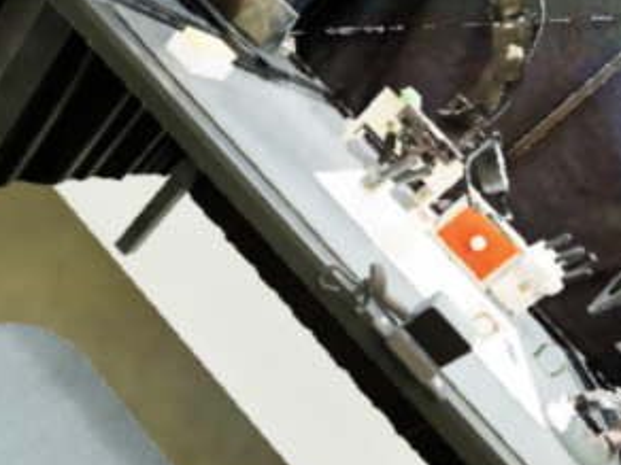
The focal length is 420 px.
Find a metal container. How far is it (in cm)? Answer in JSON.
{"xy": [579, 432], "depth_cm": 43.3}
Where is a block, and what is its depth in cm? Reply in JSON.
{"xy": [177, 49], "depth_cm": 41.4}
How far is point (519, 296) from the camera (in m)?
0.768
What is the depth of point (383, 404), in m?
1.176
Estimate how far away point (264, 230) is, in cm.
34.1
